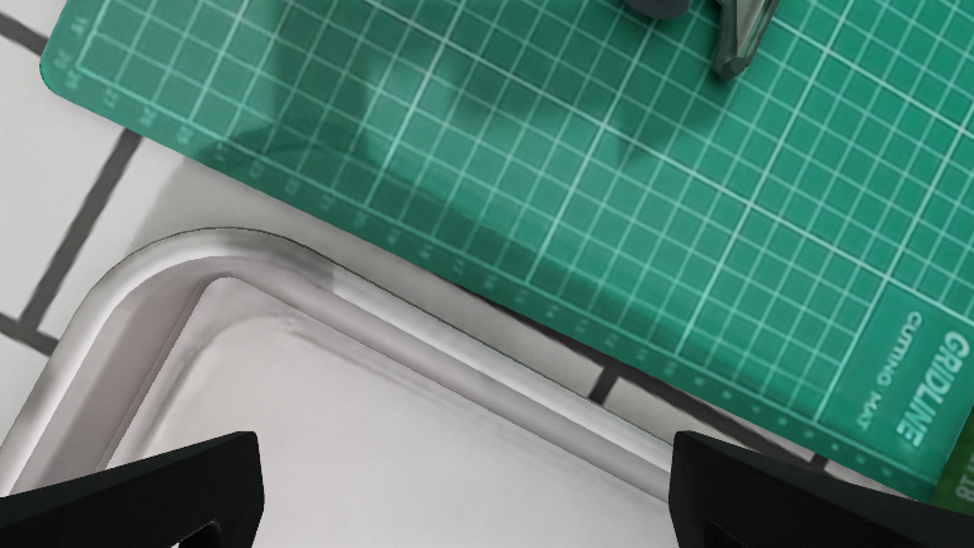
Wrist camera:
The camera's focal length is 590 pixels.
Quick one: in the hand's frame, is the grey-green car chassis up or down from the tool line, and how far, in cm?
Shift 7.8 centimetres up to line up.

Q: lateral offset of point (733,253) from the end effector's fingertips. Answer in cm.
Estimate: 7.7 centimetres right.

How far in front of the tool tip does point (776,421) sit along the tool axis, ignoring sideways offset, in cm?
Approximately 7.9 centimetres.

Determine if the end effector, advanced 20 centimetres along its pointing direction, would still be short of the grey-green car chassis. Reply YES or NO.
NO.

Give the two-axis move, ignoring depth, that centers the gripper on point (485,352). Answer in cm.
Needs 0.3 centimetres right and 0.2 centimetres up to point at point (485,352).

How far do I shift left or right to line up with the grey-green car chassis, in cm?
Around 7.4 centimetres right.

How far does the arm still need to advance before the fingertips are even with point (485,352), in cm?
It's 4.2 centimetres.

